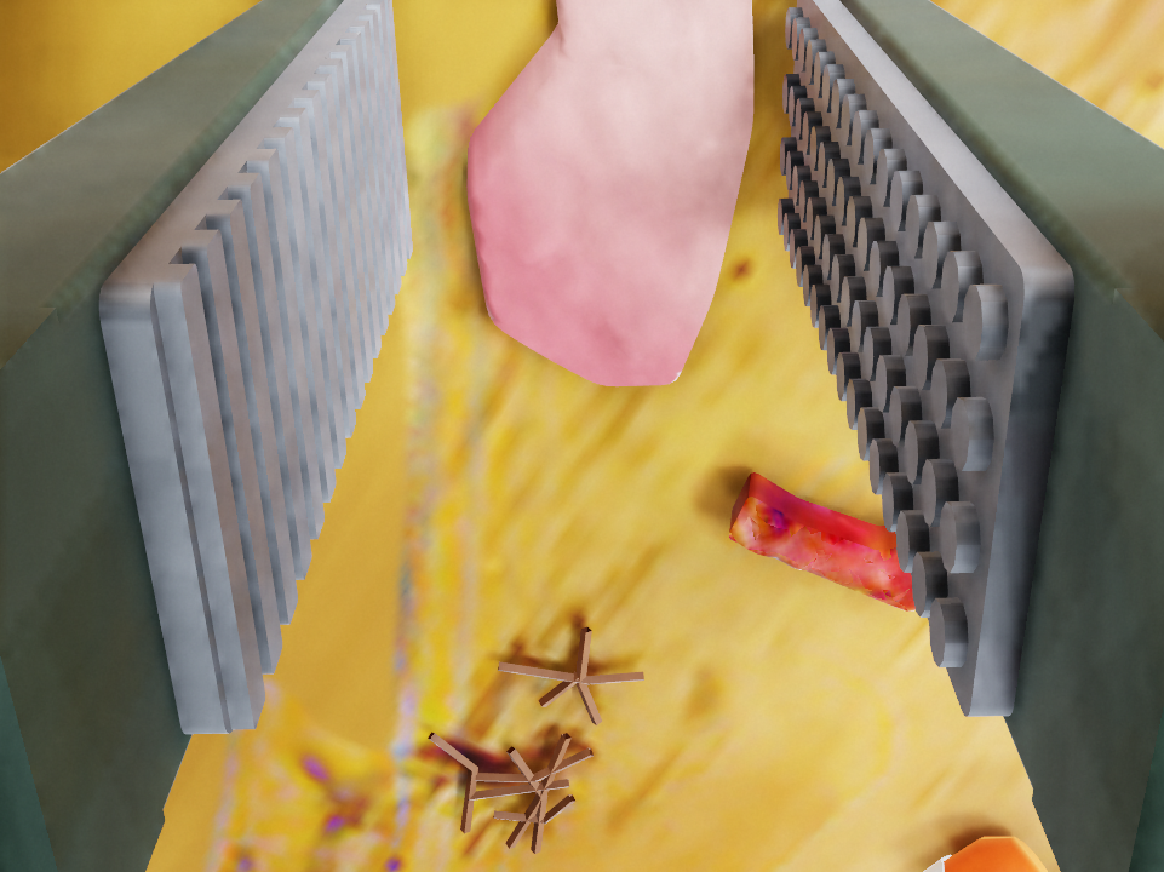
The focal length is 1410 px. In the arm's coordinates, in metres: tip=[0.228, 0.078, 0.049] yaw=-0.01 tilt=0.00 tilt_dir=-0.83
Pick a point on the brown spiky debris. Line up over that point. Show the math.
Brown spiky debris: pixel (540, 797)
Where the gripper would land: (591, 111)
Gap right in the picture ≈ -0.007 m
Gap up in the picture ≈ -0.079 m
Picture right, in the arm's axes = (cos(yaw), sin(yaw)) = (cos(-0.01), sin(-0.01)) = (1.000, -0.010)
Picture up, in the arm's axes = (-sin(yaw), cos(yaw)) = (0.010, 1.000)
Move = gap right · picture right + gap up · picture up = -0.007 · (1.000, -0.010) + (-0.079) · (0.010, 1.000) = (-0.008, -0.079) m
Target = tip + move = (0.228, 0.078) + (-0.008, -0.079) = (0.220, -0.001) m
Length of the move = √((-0.008)² + (-0.079)²) = 0.079 m
Lined up already (within 0.02 m)? 0.079 ≥ 0.02, so no
